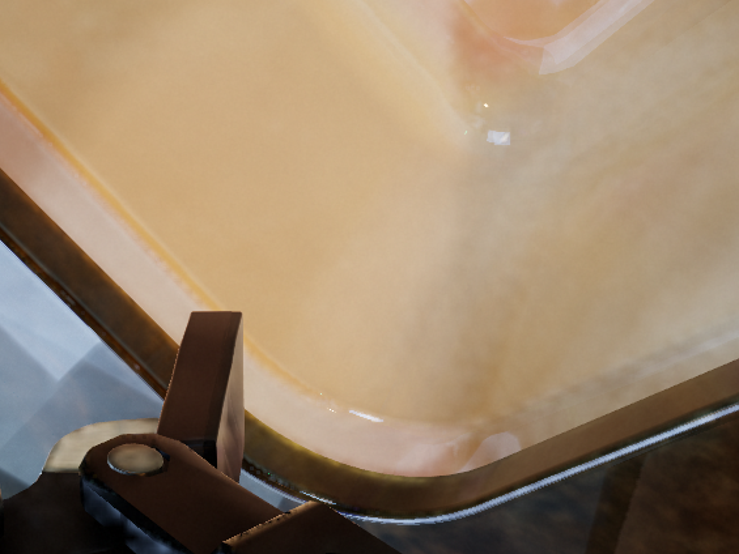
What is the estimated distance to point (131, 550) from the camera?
0.110 metres

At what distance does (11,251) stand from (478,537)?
0.186 metres

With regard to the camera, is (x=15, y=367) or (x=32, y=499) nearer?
(x=32, y=499)

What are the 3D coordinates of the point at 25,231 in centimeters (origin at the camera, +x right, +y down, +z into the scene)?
(-11.9, -1.6, 39.1)

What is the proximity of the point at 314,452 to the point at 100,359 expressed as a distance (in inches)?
3.34

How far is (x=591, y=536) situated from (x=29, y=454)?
23.3 centimetres

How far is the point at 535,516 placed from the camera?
0.360 meters

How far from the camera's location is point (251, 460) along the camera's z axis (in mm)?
408

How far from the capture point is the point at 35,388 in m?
0.430

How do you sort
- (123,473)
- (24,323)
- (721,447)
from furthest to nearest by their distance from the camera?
(24,323) → (721,447) → (123,473)

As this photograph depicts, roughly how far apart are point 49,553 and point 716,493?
25.4 centimetres

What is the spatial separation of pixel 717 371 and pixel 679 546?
5.8cm

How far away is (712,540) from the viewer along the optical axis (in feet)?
1.102

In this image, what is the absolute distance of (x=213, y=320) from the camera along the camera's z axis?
0.150 m

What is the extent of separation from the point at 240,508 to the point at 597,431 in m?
0.256

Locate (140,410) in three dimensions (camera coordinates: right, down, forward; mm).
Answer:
(-83, 49, 411)

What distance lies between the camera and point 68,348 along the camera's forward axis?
0.407 metres

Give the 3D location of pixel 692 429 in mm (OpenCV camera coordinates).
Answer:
(89, 42, 314)

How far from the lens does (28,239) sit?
1.282 feet

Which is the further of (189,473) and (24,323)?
(24,323)

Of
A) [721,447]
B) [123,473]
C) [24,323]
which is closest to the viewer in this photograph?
[123,473]

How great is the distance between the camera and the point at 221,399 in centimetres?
13.0

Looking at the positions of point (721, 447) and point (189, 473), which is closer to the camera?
point (189, 473)
